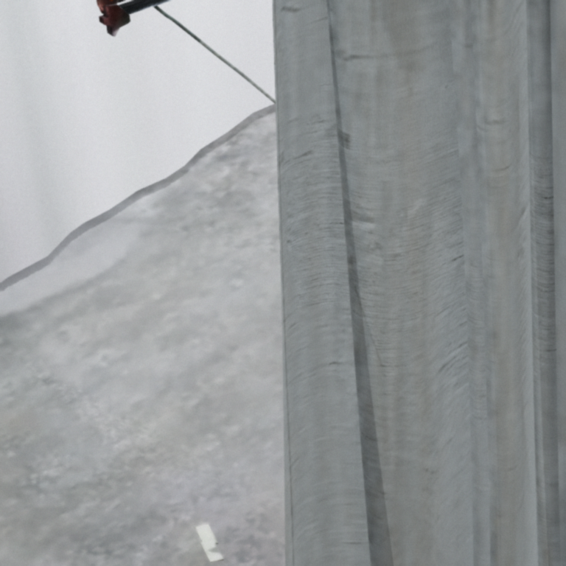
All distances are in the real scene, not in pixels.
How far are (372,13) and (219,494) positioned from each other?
202.4cm

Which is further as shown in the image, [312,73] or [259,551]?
[259,551]

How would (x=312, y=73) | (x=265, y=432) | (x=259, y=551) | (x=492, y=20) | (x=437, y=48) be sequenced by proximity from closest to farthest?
(x=492, y=20) → (x=437, y=48) → (x=312, y=73) → (x=259, y=551) → (x=265, y=432)

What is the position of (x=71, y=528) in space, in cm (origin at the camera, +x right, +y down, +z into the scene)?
(-36.4, 42.2, 377.9)

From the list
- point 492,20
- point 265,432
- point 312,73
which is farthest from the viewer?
point 265,432

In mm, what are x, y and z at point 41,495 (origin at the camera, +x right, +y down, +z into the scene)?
(-424, 374, 3855)

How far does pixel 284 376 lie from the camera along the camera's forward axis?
2.260 meters

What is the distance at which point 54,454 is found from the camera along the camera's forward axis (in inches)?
155.25

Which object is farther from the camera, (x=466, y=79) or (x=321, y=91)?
(x=321, y=91)

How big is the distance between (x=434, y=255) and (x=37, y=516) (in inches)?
74.30

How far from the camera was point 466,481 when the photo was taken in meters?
2.291

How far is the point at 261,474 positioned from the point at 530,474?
1.692 metres

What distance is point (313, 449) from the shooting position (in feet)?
7.768

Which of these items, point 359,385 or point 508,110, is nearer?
point 508,110

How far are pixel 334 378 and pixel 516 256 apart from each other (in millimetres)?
391

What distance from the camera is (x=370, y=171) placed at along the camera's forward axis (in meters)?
1.994

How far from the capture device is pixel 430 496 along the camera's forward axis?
224.3cm

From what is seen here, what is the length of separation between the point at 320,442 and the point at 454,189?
0.439 meters

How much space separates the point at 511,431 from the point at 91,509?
182.2 cm

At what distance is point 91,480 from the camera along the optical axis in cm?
387.6

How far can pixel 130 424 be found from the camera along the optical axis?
157.22 inches

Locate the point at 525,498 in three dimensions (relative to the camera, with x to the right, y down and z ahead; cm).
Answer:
(24.1, 21.5, 218.4)

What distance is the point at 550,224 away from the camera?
1941mm
